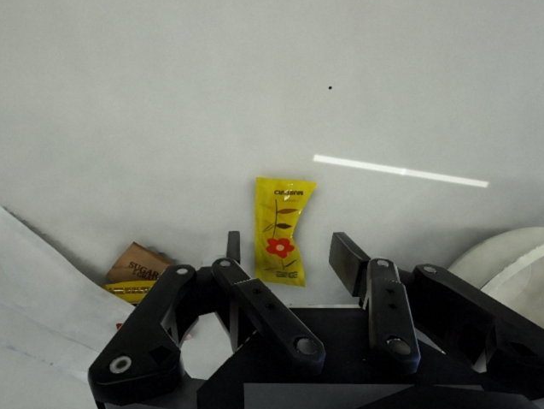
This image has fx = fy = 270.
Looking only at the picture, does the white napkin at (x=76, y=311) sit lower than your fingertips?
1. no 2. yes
2.
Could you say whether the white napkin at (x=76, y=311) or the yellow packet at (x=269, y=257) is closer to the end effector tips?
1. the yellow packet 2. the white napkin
1.
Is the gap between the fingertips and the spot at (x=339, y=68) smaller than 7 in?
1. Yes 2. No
1.
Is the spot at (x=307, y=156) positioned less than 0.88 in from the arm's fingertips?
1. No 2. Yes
1.
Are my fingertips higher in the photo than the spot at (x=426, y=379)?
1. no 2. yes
2.
